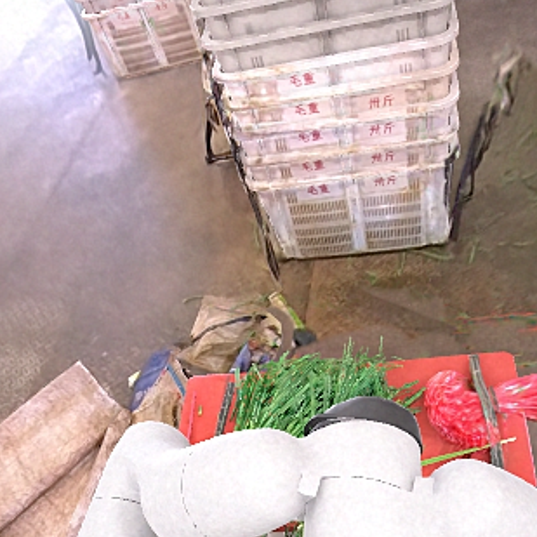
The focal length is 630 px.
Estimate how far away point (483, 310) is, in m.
1.834
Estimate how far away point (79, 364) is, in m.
2.051
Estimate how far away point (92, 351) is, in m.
2.112
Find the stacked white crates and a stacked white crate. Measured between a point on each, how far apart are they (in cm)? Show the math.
Stacked white crates: at (334, 214), depth ≈ 197.7 cm
Stacked white crate: at (296, 37), depth ≈ 154.3 cm
Difference in the image plane ≈ 37.6 cm
Depth difference = 197.7 - 154.3 = 43.4 cm
Distance = √(difference in the image plane² + depth difference²) = √(37.6² + 43.4²) = 57.4 cm
